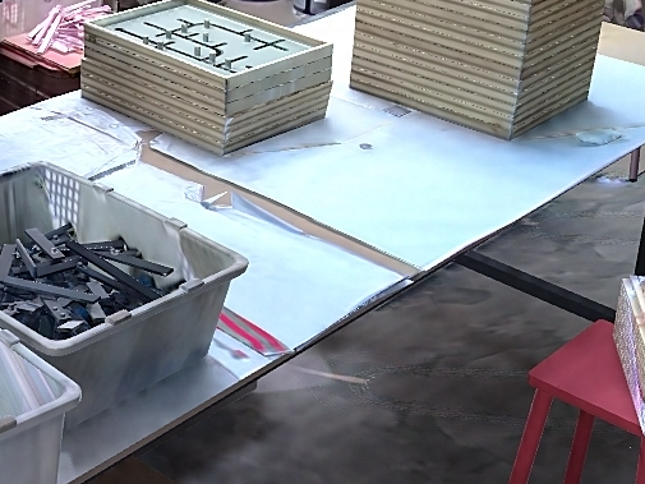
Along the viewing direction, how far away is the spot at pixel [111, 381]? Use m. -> 1.85
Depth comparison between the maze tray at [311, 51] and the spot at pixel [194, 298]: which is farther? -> maze tray at [311, 51]
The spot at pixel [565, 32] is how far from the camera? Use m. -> 2.77
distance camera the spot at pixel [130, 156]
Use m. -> 2.57
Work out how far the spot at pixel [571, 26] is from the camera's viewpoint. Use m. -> 2.79
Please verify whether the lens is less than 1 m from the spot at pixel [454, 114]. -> no
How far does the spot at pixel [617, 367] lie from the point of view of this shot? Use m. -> 2.57
